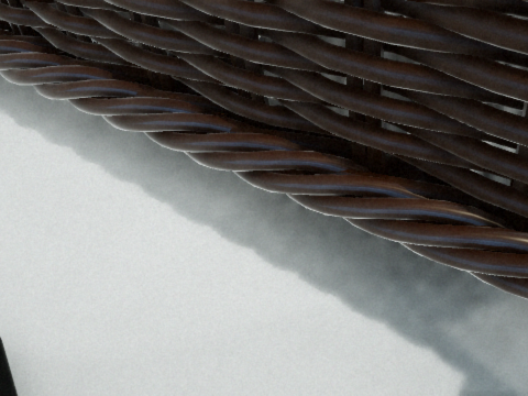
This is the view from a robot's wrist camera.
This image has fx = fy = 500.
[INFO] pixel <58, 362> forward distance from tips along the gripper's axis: 12 mm
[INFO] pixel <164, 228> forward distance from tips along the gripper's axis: 35 mm
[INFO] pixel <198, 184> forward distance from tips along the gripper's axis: 44 mm
